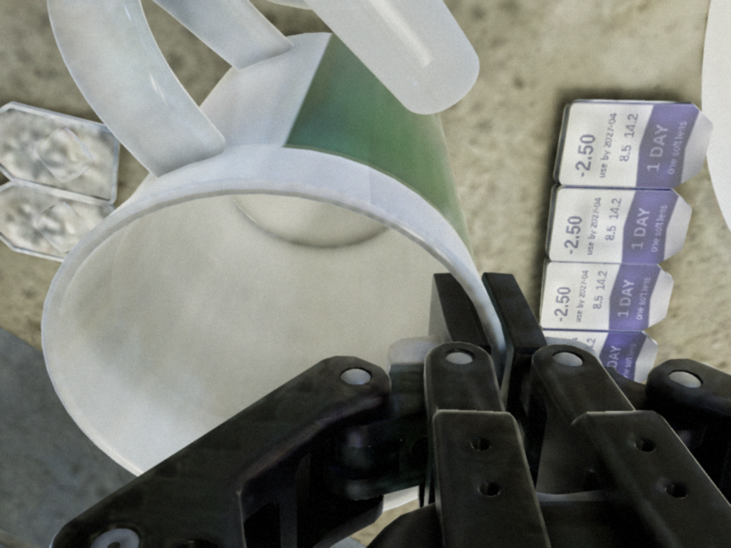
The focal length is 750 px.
the surface at 213,238 vs the blister strip at 609,258, which is further away
Use a full sentence. Answer: Depth comparison of the surface at 213,238 and the blister strip at 609,258: the farther is the blister strip at 609,258.
closer one? the surface at 268,428 / the surface at 575,320
Use a full sentence. Answer: When the surface at 268,428 and the surface at 575,320 are compared by distance to the camera, the closer is the surface at 268,428.
How much more remote from the camera is the surface at 612,210 than the surface at 197,507? Use a full sentence. Answer: Along the optical axis, the surface at 612,210 is offset behind the surface at 197,507 by 15.9 cm.
How far into the scene is the surface at 262,215, counting from the camera? Use a full sentence. Answer: In camera coordinates, the surface at 262,215 has a depth of 24.7 cm.
how far the blister strip at 609,258 from the surface at 612,210
Use a full sentence. Answer: The straight-line distance between the blister strip at 609,258 and the surface at 612,210 is 1.9 cm.
